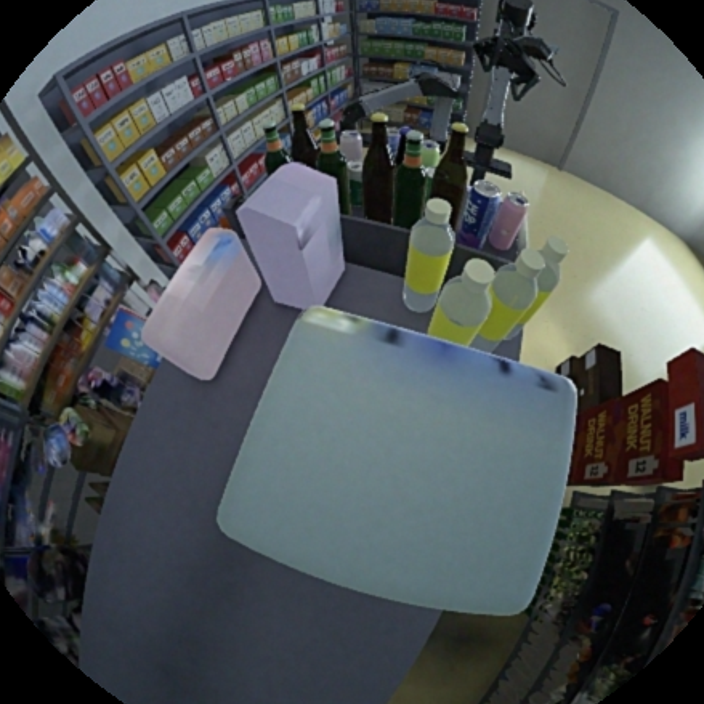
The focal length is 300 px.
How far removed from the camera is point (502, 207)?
52.9cm

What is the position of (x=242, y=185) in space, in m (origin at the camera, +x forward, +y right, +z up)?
(1.918, -0.841, 1.259)

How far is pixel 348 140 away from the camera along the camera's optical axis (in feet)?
2.076

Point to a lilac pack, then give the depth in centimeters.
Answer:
[292,268], 46.8 centimeters

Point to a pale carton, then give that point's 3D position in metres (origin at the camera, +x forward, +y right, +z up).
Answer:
(204, 307), at (0.454, -0.248, 0.073)

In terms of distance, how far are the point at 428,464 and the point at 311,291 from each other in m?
0.375

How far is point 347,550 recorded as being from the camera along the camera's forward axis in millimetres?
203

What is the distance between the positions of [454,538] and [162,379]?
2.019 ft

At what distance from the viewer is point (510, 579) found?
17.7 centimetres

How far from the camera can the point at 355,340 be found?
10.81 inches

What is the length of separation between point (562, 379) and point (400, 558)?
0.738 feet

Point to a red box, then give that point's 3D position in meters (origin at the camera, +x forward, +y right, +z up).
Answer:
[690,404], at (0.570, 1.251, -0.217)

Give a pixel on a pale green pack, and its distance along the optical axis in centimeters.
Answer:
(372, 481), 22.5 centimeters

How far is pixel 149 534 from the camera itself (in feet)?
1.398

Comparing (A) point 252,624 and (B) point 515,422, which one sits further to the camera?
(A) point 252,624

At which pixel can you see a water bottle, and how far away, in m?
[459,313], 0.335 m

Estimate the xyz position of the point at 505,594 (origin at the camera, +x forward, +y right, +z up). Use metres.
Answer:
(0.172, 0.129, -0.210)

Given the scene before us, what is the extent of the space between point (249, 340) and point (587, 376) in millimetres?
1857

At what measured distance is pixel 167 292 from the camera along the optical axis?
1.381 feet

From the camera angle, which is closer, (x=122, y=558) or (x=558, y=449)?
(x=558, y=449)

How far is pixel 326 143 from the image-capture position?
19.33 inches

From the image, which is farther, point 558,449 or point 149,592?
point 149,592
